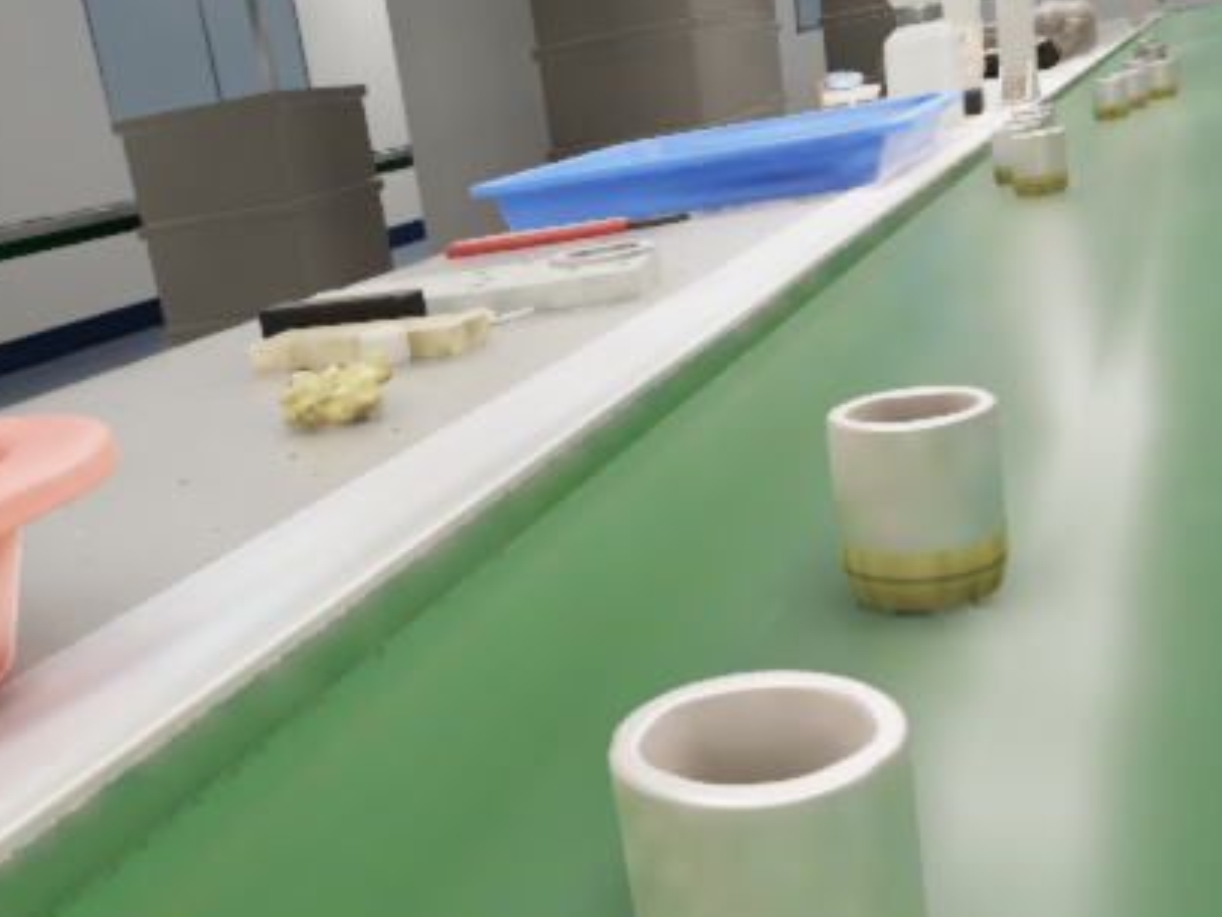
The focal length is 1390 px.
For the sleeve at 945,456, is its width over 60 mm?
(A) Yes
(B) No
B
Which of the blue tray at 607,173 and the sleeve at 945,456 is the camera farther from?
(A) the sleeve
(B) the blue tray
B
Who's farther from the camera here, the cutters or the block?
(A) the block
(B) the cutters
B
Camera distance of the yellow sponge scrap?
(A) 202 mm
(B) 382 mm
B
